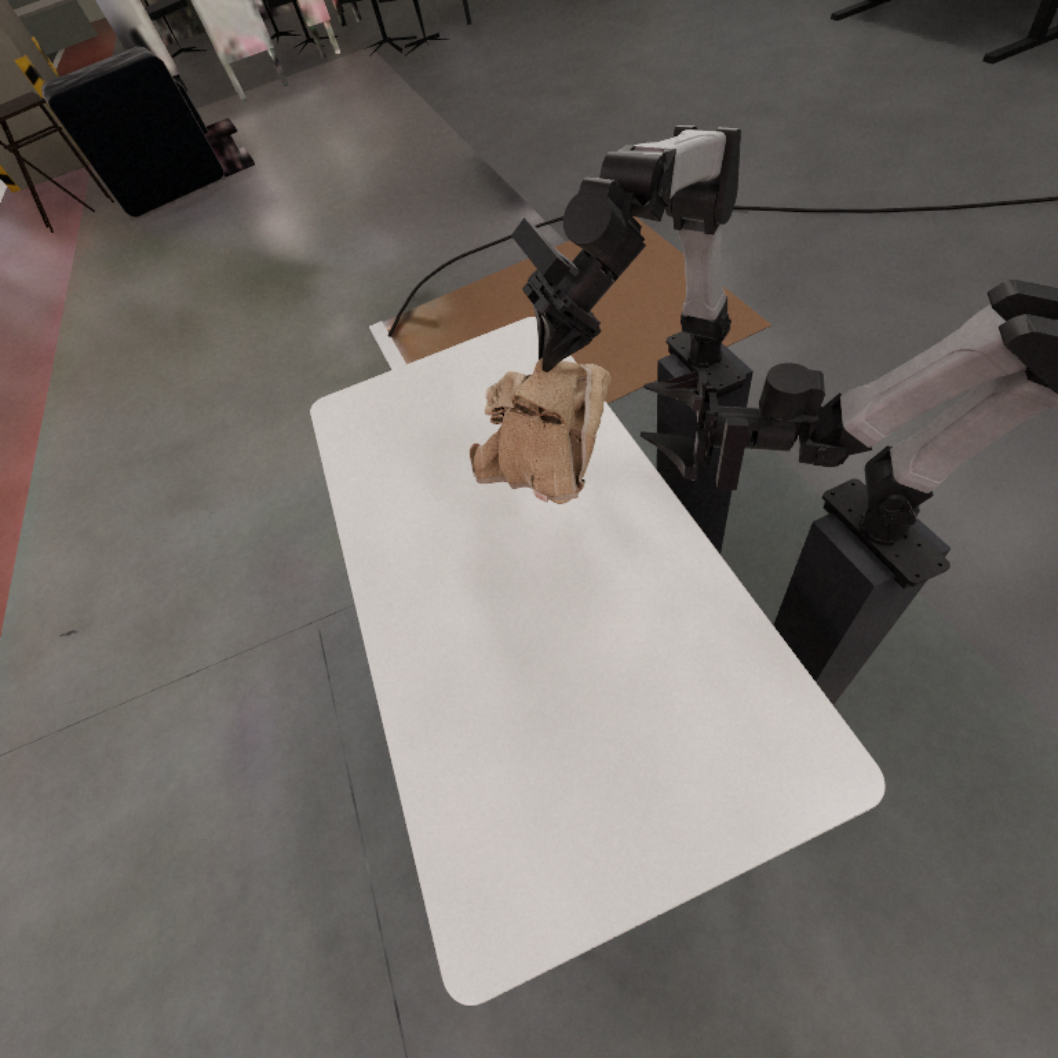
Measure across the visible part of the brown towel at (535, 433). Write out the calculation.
True size: about 18.9 cm
Endpoints: (521, 487), (553, 367)
Size in the image = sqrt((553 - 521)^2 + (487 - 367)^2) = 124 px
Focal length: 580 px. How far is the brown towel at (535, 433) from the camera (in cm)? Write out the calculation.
Depth = focal length * true size / size in the image = 580 * 18.9 / 124 = 88.4 cm
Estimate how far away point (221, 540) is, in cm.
227.9
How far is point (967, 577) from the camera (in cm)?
166.7
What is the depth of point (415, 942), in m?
1.395
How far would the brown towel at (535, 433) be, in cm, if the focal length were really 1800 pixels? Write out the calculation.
Depth = focal length * true size / size in the image = 1800 * 18.9 / 124 = 274.4 cm
